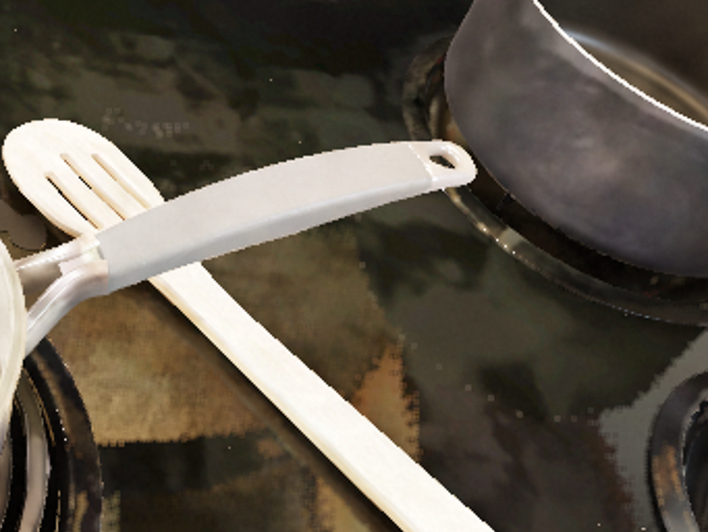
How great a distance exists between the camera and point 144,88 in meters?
0.535

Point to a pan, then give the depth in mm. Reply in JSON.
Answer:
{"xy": [289, 185], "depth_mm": 376}

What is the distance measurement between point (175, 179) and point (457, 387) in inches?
6.17

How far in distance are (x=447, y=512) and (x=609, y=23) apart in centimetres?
37.8

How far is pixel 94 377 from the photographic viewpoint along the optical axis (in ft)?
1.345

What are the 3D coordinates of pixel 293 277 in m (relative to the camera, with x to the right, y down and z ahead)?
(-0.027, 0.005, 0.487)

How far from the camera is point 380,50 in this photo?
0.637 metres

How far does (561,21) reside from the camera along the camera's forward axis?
683 millimetres

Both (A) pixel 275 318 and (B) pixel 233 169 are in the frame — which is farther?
(B) pixel 233 169

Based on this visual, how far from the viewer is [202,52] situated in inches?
22.55

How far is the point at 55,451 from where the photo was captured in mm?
383

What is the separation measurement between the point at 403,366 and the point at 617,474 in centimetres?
9.9

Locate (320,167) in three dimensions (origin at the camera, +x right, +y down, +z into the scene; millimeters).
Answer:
(-12, -35, 384)

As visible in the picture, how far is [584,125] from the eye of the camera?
0.514m

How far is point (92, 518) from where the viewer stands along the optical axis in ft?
1.205

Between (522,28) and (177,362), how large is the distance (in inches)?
9.13

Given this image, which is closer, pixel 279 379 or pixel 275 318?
pixel 279 379
